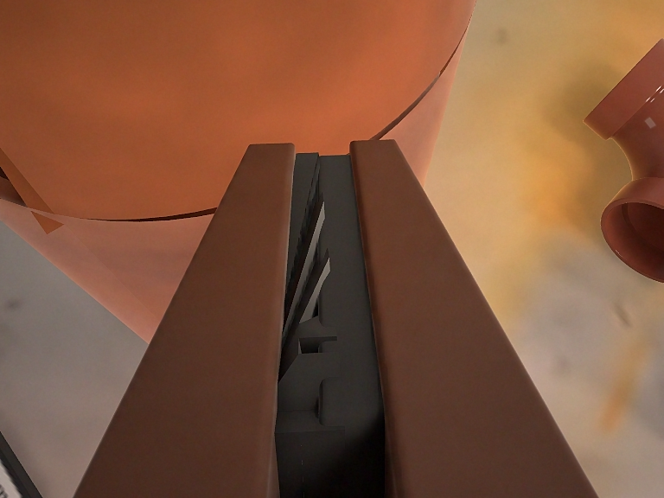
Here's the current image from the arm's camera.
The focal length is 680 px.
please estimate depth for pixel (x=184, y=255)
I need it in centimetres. It's 11.2 centimetres away.
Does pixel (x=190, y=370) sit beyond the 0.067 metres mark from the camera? No.
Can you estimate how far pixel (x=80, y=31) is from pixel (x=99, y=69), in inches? I get 0.2 inches.
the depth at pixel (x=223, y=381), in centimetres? Roughly 3.2 centimetres.
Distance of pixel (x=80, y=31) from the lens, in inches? 2.6 inches from the camera.
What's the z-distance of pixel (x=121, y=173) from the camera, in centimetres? The camera is 8.7 centimetres from pixel (x=121, y=173).
